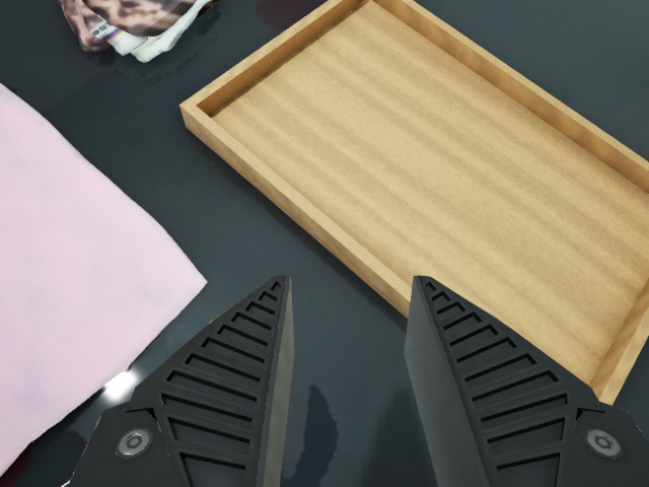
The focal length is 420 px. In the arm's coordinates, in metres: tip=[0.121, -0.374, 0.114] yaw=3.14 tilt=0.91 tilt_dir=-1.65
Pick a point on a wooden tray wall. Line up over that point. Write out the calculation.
Wooden tray wall: at (293, 198)
Spot straight below the gripper: (308, 375)
Error right in the image ≈ -0.014 m
Error up in the image ≈ 0.111 m
Image right, in the arm's axes = (cos(yaw), sin(yaw)) = (cos(3.14), sin(3.14)) = (-1.000, 0.002)
Image up, in the arm's axes = (-sin(yaw), cos(yaw)) = (-0.002, -1.000)
Move = error right × image right + error up × image up = -0.014 × (-1.000, 0.002) + 0.111 × (-0.002, -1.000) = (0.014, -0.111) m
New position = tip + move = (0.121, -0.374) + (0.014, -0.111) = (0.135, -0.485) m
Distance to move = √(0.014² + (-0.111)²) = 0.112 m
Lined up already (within 0.02 m)? 0.112 ≥ 0.02, so no
